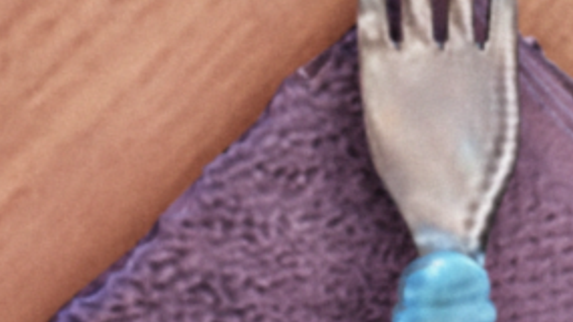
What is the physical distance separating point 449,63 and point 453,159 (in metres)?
0.016

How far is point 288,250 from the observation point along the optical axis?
15.5cm

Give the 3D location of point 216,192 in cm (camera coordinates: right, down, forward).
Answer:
(-1.1, 0.5, 15.2)

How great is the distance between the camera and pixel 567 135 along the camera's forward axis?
0.516 ft

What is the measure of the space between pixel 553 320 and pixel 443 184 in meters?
0.042

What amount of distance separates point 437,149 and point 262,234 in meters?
0.033

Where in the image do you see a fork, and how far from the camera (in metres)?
[431, 89], 0.144 metres

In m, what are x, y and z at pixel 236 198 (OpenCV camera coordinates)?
(-0.008, 0.006, 0.152)

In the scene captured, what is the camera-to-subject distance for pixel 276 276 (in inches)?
6.10

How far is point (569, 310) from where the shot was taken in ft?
0.538

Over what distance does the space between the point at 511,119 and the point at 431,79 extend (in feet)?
0.048

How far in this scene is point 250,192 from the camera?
6.00 inches

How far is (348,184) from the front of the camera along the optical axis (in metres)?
0.154

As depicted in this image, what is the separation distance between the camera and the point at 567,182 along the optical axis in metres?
0.160

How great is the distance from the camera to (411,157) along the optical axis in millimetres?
144
